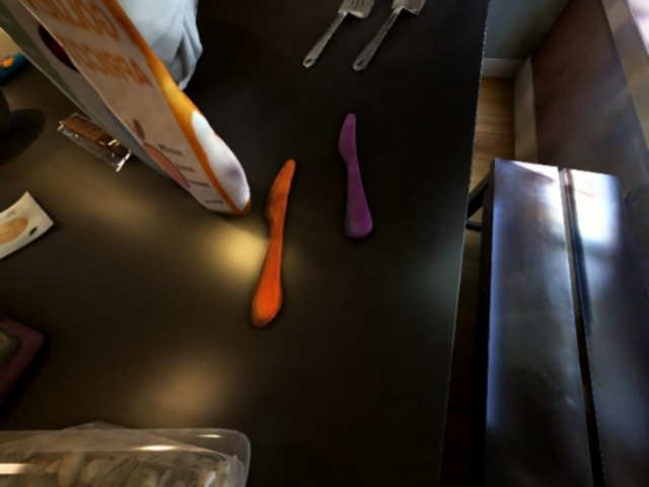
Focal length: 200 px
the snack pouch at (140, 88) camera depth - 10.9 cm
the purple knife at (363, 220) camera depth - 19.2 cm
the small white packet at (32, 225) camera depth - 23.6 cm
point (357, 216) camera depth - 19.5 cm
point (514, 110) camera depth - 124.4 cm
